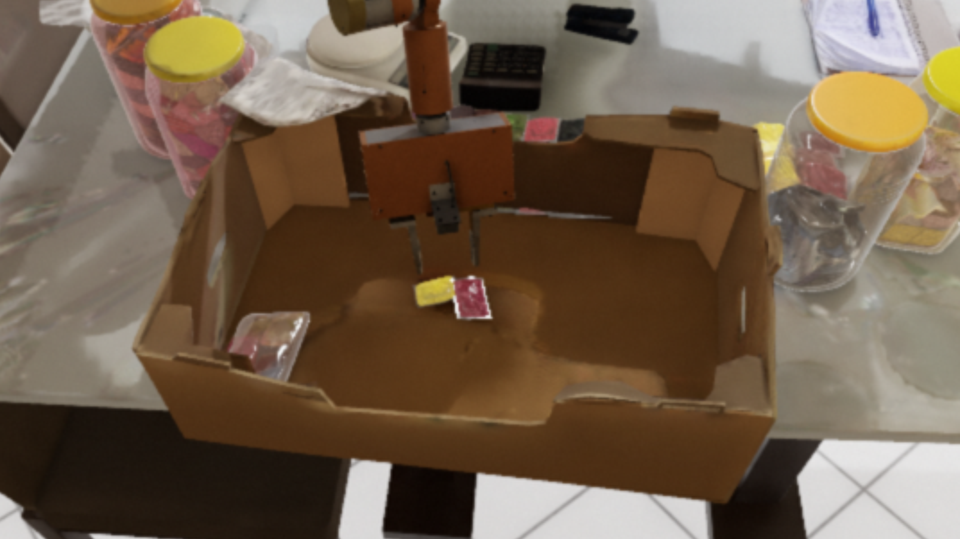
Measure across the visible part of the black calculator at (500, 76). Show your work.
True size ≈ 11.7 cm
Edges: (462, 75), (542, 79)
Size in the image = sqrt((542 - 462)^2 + (79 - 75)^2) = 80 px
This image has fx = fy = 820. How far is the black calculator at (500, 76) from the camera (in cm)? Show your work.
Distance from the camera = focal length * true size / size in the image = 820 * 11.7 / 80 = 119.9 cm
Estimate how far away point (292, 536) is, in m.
1.167
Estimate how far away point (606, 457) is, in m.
0.791
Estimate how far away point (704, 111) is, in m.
0.892
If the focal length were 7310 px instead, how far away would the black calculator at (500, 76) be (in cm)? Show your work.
Distance from the camera = focal length * true size / size in the image = 7310 * 11.7 / 80 = 1069.1 cm
